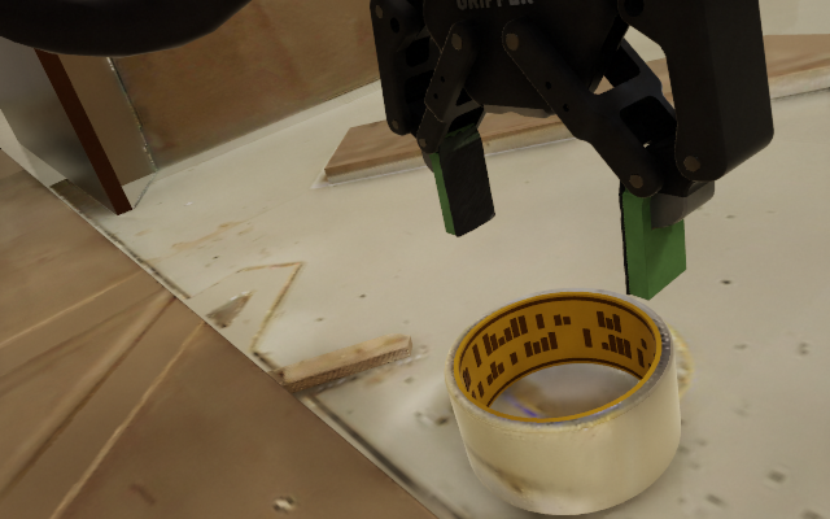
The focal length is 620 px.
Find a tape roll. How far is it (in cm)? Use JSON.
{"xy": [599, 330], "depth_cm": 27.5}
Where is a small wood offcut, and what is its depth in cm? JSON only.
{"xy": [297, 378], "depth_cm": 32.7}
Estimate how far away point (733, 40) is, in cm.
15.5
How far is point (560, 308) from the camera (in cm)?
27.7
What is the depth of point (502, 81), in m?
0.211
